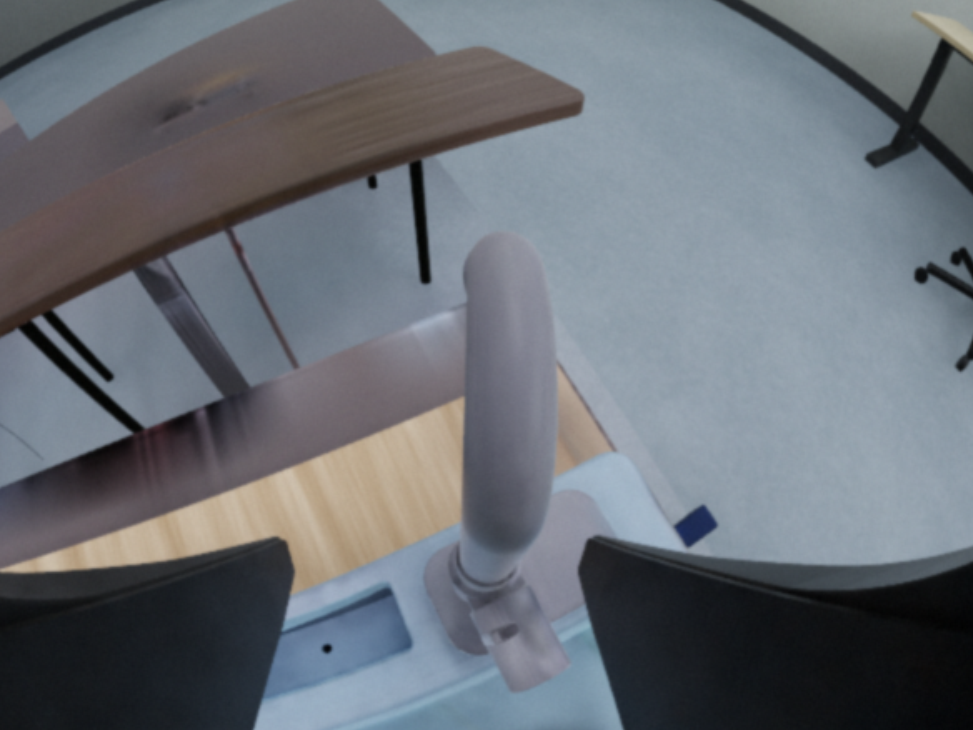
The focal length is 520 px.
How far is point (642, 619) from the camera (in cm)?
6.6
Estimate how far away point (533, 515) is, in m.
0.098
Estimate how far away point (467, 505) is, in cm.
10.2
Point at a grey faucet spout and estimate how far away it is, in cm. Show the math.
Pixel: (503, 392)
Edges: (465, 410), (558, 413)
Size in pixels = √((558 − 465)² + (413 − 410)²) = 93 px
Real size ≈ 1.8 cm
Distance = focal length × real size ÷ size in pixels = 520 × 1.8 ÷ 93 = 10.1 cm
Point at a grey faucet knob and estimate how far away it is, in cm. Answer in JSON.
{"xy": [532, 649], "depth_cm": 15.5}
